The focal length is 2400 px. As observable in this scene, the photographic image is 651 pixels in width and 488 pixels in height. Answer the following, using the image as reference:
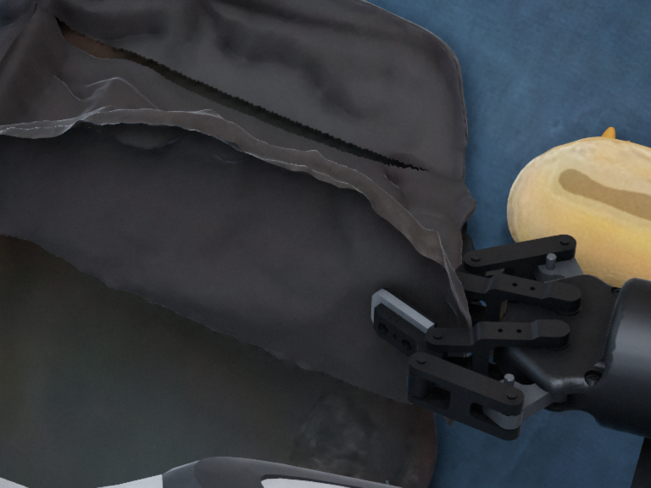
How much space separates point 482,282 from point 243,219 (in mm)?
123

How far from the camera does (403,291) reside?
3.888 ft

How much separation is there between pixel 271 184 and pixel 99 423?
0.258 m

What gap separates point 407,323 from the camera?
116.9cm

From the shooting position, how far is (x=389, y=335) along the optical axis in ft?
3.854

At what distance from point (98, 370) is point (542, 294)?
0.322 meters

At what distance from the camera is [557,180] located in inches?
52.89

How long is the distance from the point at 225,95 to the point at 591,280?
1.052 feet

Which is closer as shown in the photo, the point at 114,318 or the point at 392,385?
the point at 392,385

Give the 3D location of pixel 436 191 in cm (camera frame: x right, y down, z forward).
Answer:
(6.4, -3.0, 138.0)

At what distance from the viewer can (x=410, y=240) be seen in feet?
3.754

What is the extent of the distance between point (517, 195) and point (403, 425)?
0.488 feet

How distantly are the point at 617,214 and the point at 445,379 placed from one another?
0.792 feet

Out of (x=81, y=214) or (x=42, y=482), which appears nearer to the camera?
(x=81, y=214)

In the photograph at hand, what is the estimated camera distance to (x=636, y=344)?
1.129m

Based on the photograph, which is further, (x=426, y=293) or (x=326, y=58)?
(x=326, y=58)

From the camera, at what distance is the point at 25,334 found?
4.550 ft

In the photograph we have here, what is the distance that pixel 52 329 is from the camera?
138.8 cm

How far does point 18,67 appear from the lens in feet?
4.443

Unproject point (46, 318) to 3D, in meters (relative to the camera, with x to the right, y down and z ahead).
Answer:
(-0.162, 0.043, 1.389)

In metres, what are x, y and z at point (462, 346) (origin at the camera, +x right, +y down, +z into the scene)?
(0.066, 0.049, 1.151)
